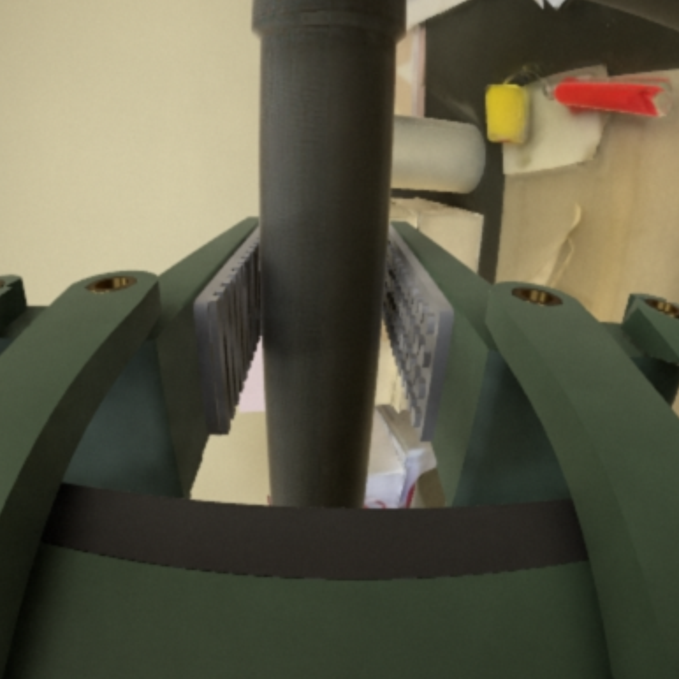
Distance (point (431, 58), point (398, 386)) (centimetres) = 45.9
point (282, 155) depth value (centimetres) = 7.1
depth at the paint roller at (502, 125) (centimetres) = 36.1
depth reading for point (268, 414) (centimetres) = 9.7
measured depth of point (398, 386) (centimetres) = 54.9
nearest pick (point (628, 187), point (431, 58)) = point (628, 187)
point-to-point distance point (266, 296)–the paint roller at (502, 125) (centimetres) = 37.1
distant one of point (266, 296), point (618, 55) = point (618, 55)
